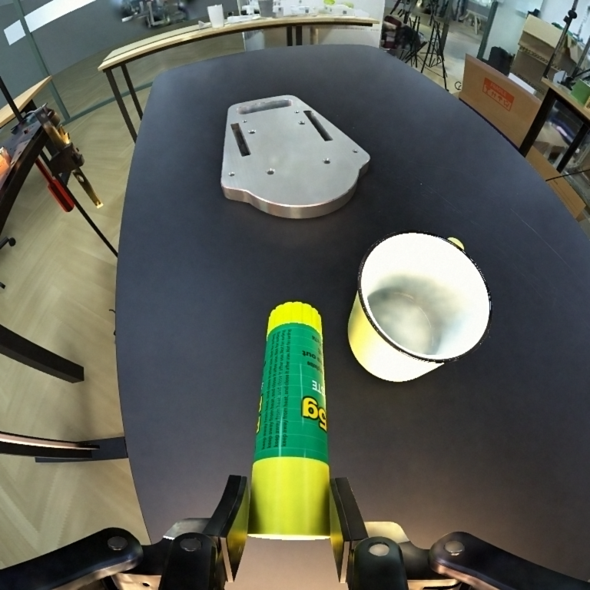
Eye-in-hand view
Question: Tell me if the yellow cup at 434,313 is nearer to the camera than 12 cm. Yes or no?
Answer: No.

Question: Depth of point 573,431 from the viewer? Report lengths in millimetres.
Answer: Approximately 185 mm.

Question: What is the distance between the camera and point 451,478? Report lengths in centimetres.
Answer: Approximately 18.5 cm.

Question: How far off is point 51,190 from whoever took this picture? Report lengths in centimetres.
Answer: Approximately 42.9 cm.

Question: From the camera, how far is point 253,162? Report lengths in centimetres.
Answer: Approximately 32.8 cm.

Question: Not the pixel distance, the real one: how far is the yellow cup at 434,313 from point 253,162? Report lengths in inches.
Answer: Approximately 10.5 in.

